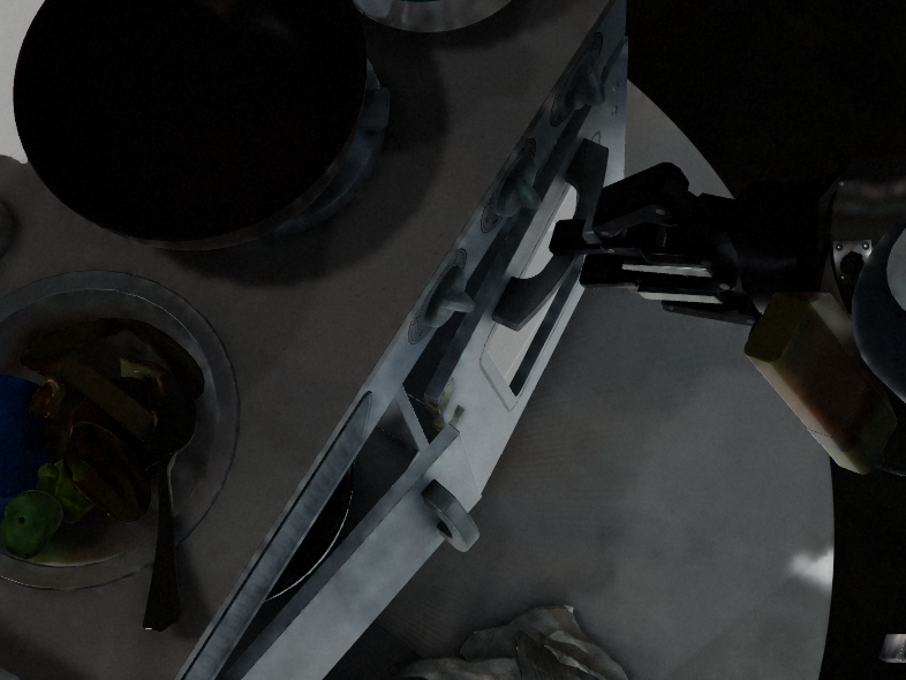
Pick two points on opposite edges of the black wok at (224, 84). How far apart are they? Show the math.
True size ≈ 17.0 cm
Opposite edges: (14, 84), (366, 84)
Apparent size = 366 - 14 = 352 px
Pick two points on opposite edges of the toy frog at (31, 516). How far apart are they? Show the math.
True size ≈ 4.6 cm
Opposite edges: (8, 551), (58, 478)
Apparent size = √((58 - 8)² + (551 - 478)²) = 88 px
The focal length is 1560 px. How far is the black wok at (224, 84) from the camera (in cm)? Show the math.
Distance from the camera = focal length × true size / apparent size = 1560 × 17.0 / 352 = 75.3 cm
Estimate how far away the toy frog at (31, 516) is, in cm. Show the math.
Distance from the camera = focal length × true size / apparent size = 1560 × 4.6 / 88 = 81.5 cm
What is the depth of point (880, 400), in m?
0.82
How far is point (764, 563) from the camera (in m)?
1.18
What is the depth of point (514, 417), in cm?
114.2
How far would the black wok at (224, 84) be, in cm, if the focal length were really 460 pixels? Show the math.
Distance from the camera = focal length × true size / apparent size = 460 × 17.0 / 352 = 22.2 cm
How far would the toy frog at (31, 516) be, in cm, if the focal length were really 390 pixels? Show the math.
Distance from the camera = focal length × true size / apparent size = 390 × 4.6 / 88 = 20.4 cm
